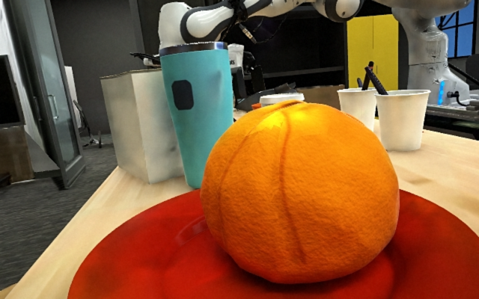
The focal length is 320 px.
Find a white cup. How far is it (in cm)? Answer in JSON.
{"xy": [408, 128], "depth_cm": 48.5}
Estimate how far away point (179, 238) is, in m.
0.273
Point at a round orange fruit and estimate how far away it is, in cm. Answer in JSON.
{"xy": [283, 164], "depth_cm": 18.9}
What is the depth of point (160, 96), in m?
0.452
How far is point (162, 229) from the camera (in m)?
0.275
